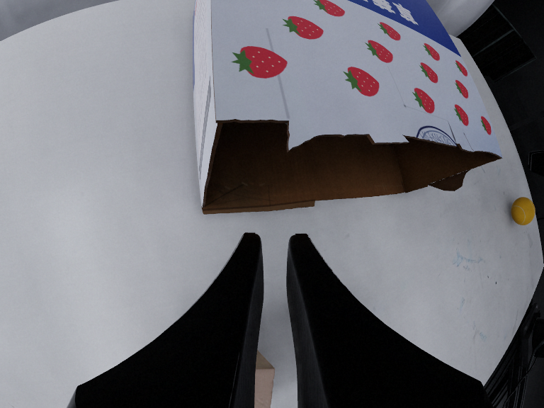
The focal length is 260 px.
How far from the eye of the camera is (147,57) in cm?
20.8

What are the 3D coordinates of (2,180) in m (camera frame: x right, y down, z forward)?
(-0.232, -0.020, 0.141)

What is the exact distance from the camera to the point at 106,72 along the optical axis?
0.629ft

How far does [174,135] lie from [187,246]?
0.298ft

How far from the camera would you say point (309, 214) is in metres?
0.23

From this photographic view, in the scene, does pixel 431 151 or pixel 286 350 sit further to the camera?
pixel 431 151

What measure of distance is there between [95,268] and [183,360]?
17.8 centimetres

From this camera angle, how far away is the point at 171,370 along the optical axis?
0.03 m

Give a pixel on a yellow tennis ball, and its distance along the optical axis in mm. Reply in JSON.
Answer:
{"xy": [518, 210], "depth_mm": 361}

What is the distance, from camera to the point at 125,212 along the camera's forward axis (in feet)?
0.59

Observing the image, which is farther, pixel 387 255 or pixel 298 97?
pixel 387 255

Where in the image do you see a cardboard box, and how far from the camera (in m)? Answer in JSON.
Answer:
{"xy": [355, 93], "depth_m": 0.099}

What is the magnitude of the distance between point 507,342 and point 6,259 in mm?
754

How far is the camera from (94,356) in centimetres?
14.6

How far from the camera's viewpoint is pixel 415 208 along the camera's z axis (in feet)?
0.91

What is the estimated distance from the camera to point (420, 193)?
11.30 inches

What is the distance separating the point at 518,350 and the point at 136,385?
0.74m

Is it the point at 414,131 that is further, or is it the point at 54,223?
the point at 54,223

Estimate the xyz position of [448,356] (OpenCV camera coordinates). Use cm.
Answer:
(23.8, 20.6, 25.9)
